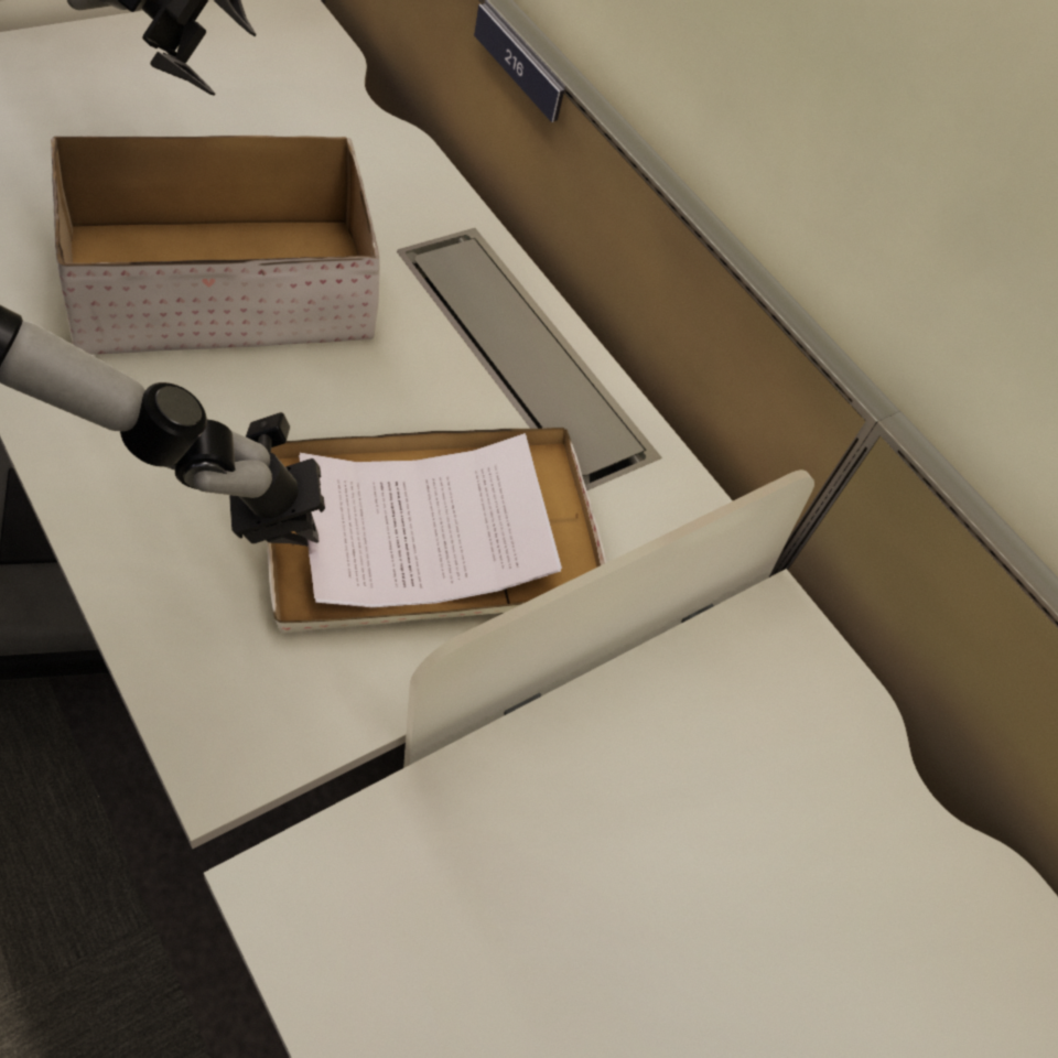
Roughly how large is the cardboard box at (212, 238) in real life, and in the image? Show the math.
Physical span ≈ 41.6 cm
Opposite edges: (55, 246), (373, 231)
Apparent span = sqrt((373 - 55)^2 + (246 - 231)^2) = 318 px
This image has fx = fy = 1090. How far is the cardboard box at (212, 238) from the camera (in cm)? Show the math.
Distance = focal length * physical span / apparent span = 1090 * 41.6 / 318 = 142.6 cm
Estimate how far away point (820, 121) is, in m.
1.216
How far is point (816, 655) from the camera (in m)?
1.354
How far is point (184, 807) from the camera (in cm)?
110.5
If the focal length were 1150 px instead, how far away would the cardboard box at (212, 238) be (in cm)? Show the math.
Distance = focal length * physical span / apparent span = 1150 * 41.6 / 318 = 150.4 cm
